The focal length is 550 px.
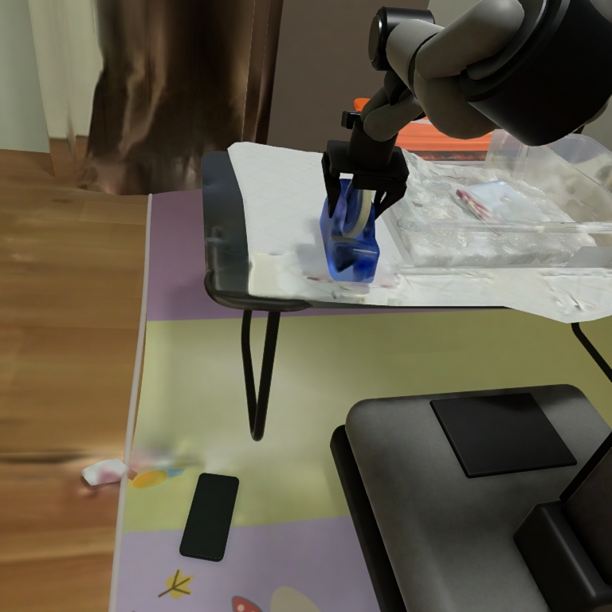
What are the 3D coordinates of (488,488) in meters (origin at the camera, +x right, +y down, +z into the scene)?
(0.272, 0.271, 0.822)

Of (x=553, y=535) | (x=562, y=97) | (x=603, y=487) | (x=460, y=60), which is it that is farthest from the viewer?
(x=553, y=535)

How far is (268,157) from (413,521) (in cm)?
70.5

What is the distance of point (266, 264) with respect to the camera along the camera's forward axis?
0.80m

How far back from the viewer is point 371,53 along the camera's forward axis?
612 millimetres

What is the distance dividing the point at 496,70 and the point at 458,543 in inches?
24.53

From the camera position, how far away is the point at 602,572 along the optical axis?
64.5 cm

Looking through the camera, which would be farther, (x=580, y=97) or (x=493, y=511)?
(x=493, y=511)

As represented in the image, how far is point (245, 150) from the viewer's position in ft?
3.56

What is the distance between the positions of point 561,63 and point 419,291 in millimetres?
501

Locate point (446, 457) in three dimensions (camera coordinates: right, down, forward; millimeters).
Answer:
(217, 233, 854)

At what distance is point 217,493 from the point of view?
3.101 feet

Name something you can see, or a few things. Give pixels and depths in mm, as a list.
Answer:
- black phone (205,528): 894 mm

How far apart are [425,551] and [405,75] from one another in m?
0.58

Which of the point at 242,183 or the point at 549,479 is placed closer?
the point at 549,479

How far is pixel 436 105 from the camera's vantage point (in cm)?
41.7

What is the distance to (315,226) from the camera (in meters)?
0.90

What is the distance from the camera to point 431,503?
0.79m
